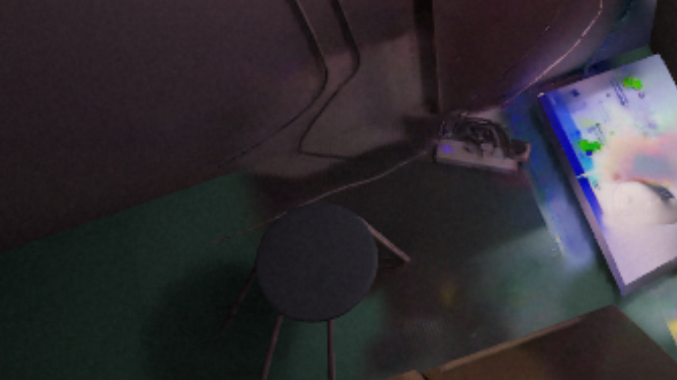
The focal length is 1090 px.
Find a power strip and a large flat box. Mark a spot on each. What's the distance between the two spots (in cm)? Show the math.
Power strip: at (490, 158), depth: about 317.2 cm
Large flat box: at (613, 120), depth: about 307.3 cm
Difference across the image: about 35.5 cm
Depth difference = 317.2 - 307.3 = 9.9 cm
Distance = sqrt(difference across the image^2 + depth difference^2) = sqrt(35.5^2 + 9.9^2) = 36.9 cm
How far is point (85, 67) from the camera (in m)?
2.645
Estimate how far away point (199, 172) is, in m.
3.251
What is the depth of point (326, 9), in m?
2.741
